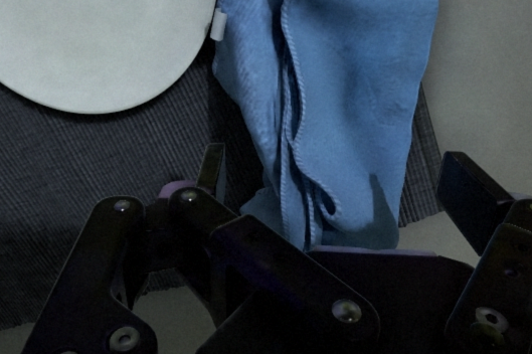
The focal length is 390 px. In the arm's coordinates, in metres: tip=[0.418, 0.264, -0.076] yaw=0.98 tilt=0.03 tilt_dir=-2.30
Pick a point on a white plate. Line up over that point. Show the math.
White plate: pixel (55, 20)
Spot straight below the gripper: (323, 141)
Offset right in the picture: about -0.131 m
Offset up in the picture: about 0.048 m
Picture right, in the arm's axes = (cos(yaw), sin(yaw)) = (cos(0.98), sin(0.98)) = (0.557, 0.830)
Picture up, in the arm's axes = (-sin(yaw), cos(yaw)) = (-0.830, 0.557)
Move = offset right * picture right + offset up * picture up = -0.131 * (0.557, 0.830) + 0.048 * (-0.830, 0.557) = (-0.113, -0.082) m
Goal = tip + move = (0.418, 0.264) + (-0.113, -0.082) = (0.305, 0.182) m
Distance to move = sqrt((-0.113)^2 + (-0.082)^2) = 0.140 m
Lined up to begin with (within 0.02 m)? 0.140 >= 0.02, so no
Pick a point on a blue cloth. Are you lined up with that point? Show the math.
Blue cloth: pixel (324, 92)
Spot straight below the gripper: (323, 141)
Offset right in the picture: about 0.000 m
Offset up in the picture: about 0.022 m
Picture right, in the arm's axes = (cos(yaw), sin(yaw)) = (cos(0.98), sin(0.98)) = (0.557, 0.830)
Picture up, in the arm's axes = (-sin(yaw), cos(yaw)) = (-0.830, 0.557)
Move = offset right * picture right + offset up * picture up = 0.000 * (0.557, 0.830) + 0.022 * (-0.830, 0.557) = (-0.018, 0.012) m
Goal = tip + move = (0.418, 0.264) + (-0.018, 0.012) = (0.400, 0.276) m
Distance to move = sqrt((-0.018)^2 + 0.012^2) = 0.022 m
Lined up (within 0.02 m)? 0.022 >= 0.02, so no
